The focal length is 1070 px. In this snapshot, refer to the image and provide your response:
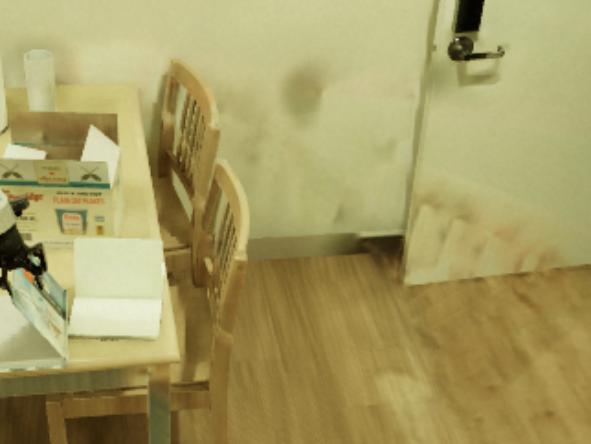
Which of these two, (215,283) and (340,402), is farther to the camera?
(340,402)

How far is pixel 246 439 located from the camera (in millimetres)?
3238

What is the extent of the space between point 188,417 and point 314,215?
3.210 ft

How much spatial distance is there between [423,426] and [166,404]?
43.71 inches

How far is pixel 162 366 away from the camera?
7.947 ft

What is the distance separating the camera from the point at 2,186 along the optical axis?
259.4 cm

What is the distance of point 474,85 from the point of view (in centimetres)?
348.0

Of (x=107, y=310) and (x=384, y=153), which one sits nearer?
(x=107, y=310)

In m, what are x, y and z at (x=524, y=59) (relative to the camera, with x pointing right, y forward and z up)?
(0.727, 3.474, 0.518)

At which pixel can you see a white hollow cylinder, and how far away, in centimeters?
(43, 81), 305.8 centimeters

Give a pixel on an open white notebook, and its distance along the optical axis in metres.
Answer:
(133,290), 2.536 metres

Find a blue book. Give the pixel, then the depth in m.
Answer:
(19, 342), 2.361 m

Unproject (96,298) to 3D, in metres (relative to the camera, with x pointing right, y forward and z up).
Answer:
(-0.477, 2.536, -0.183)

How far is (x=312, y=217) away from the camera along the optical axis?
154.77 inches

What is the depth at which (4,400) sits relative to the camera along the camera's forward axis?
3.306m

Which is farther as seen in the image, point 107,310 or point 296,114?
point 296,114

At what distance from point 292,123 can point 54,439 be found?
1430 mm

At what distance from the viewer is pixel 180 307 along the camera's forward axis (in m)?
3.039

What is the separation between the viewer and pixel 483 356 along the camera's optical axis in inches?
142.56

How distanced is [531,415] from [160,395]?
1.421 meters
